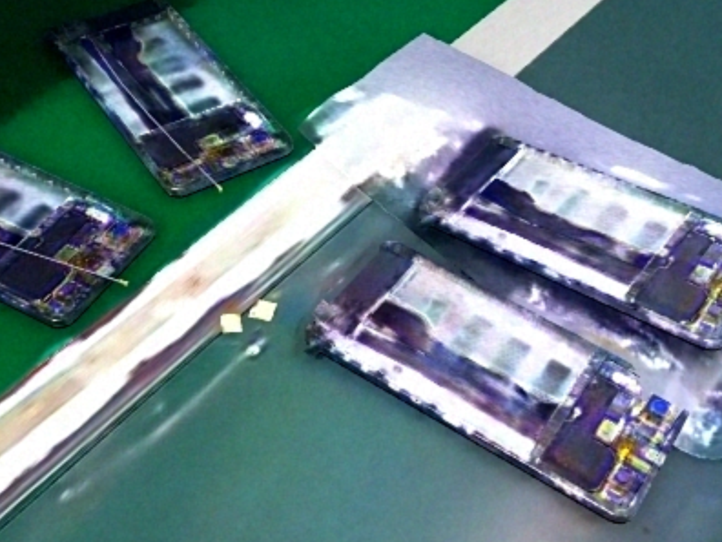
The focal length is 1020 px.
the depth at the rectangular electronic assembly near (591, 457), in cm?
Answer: 42.5 centimeters
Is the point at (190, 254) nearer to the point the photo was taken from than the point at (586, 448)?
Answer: nope
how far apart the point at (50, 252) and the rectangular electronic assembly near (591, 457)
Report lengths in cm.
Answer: 26.7 centimeters
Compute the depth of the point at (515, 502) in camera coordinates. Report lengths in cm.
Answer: 41.7 centimeters
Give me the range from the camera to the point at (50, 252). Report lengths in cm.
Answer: 48.7 centimeters
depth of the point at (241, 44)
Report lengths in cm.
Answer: 61.8 centimeters
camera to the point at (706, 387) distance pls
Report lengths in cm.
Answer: 44.8 centimeters
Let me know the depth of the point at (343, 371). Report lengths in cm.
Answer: 45.7 centimeters
